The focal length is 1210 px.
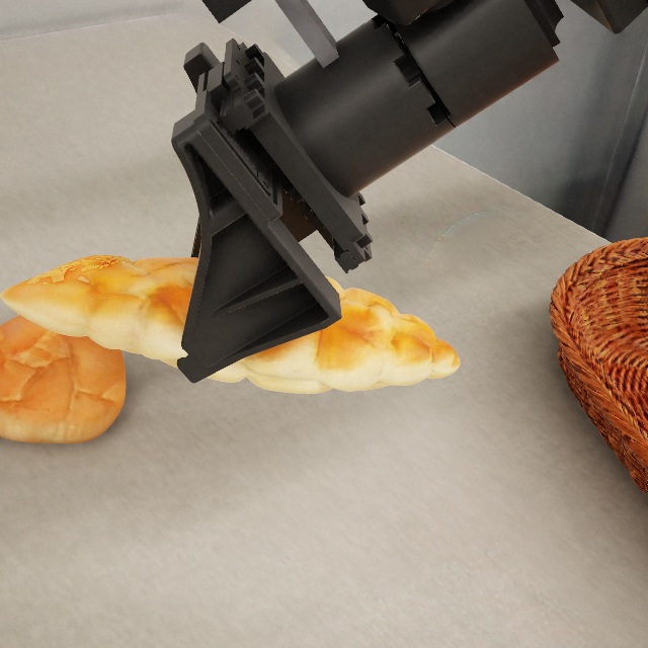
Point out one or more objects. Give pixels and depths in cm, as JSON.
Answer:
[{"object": "golden braided bread", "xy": [106, 288], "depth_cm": 52.7}]

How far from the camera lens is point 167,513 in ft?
1.941

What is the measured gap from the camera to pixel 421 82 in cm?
47.5

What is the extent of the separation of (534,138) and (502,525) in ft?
3.699

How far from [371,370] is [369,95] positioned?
12.6 centimetres

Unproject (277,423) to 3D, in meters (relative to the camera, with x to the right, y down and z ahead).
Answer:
(-0.025, 0.055, 0.661)

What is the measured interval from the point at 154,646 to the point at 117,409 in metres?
0.148

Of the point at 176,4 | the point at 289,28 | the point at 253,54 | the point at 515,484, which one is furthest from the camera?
the point at 289,28

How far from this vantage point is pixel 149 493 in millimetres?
601

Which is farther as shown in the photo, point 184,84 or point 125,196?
point 184,84

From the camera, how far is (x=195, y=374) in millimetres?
525

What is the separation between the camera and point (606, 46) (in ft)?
5.471

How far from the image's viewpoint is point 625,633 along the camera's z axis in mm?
567

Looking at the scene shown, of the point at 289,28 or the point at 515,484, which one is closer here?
the point at 515,484

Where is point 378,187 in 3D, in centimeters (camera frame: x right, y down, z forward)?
(4.1, -10.3, 90.8)

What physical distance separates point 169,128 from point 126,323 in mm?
455

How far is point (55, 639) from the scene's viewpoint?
0.519 metres

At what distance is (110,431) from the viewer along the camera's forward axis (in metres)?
0.636
